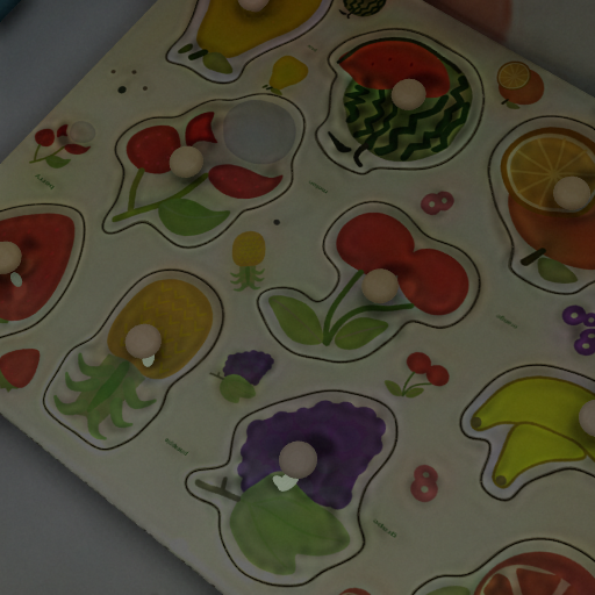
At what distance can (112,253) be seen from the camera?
452 millimetres

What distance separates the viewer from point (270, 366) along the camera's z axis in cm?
42.8

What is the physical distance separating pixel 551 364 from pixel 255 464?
0.099 meters

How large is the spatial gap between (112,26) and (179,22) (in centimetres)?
2.9

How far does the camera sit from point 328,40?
0.477 meters

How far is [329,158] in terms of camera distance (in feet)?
1.503

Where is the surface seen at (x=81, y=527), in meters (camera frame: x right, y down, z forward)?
(-0.069, 0.074, 0.421)

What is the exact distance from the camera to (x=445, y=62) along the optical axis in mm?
467

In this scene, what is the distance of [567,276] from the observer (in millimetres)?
427

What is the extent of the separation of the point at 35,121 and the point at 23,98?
0.012 meters

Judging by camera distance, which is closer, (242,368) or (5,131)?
(242,368)

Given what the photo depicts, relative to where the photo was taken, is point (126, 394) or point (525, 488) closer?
point (525, 488)

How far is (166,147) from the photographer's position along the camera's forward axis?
1.532 ft

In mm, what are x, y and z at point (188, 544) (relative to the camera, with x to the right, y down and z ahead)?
(-34, 77, 407)

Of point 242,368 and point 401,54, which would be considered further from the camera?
point 401,54

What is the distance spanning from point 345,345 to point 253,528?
0.066m

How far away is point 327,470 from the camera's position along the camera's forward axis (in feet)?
1.349
